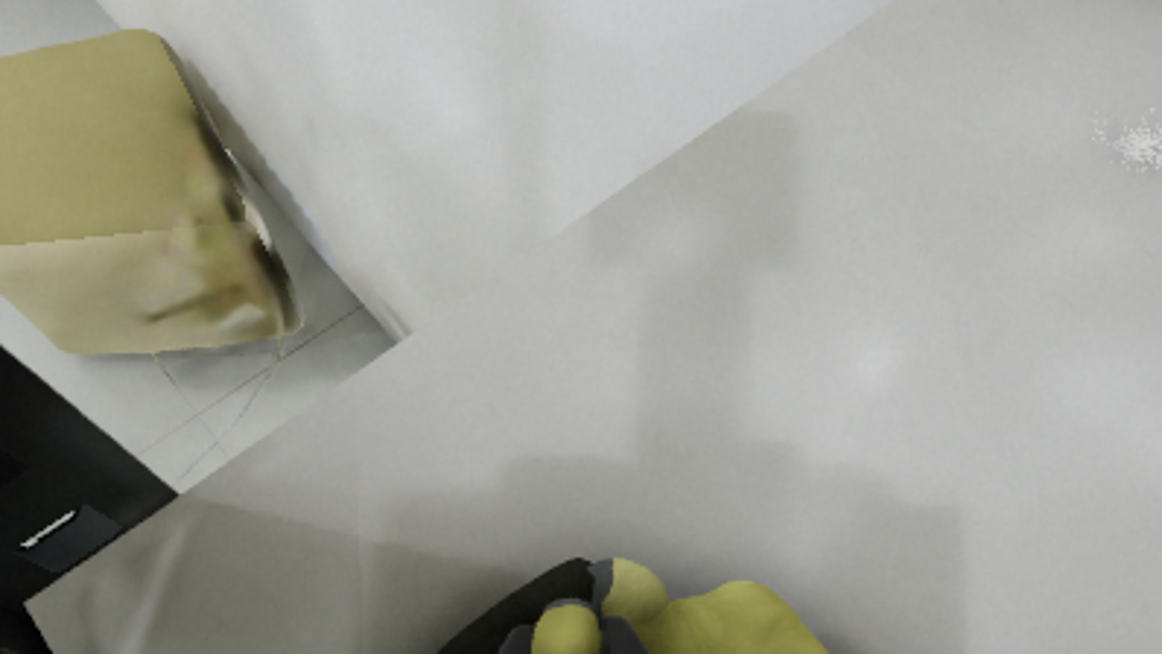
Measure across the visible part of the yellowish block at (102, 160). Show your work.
True size ≈ 46.5 cm
Edge pixels: (77, 41), (142, 352)
Size in the image = √((142 - 77)² + (352 - 41)²) = 318 px
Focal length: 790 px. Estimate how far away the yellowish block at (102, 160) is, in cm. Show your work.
Depth = focal length · true size / size in the image = 790 · 46.5 / 318 = 115.5 cm
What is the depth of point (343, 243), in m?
1.19
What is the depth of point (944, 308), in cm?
16.8
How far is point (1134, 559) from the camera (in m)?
0.15
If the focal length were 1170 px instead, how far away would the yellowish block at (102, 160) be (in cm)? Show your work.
Depth = focal length · true size / size in the image = 1170 · 46.5 / 318 = 171.1 cm
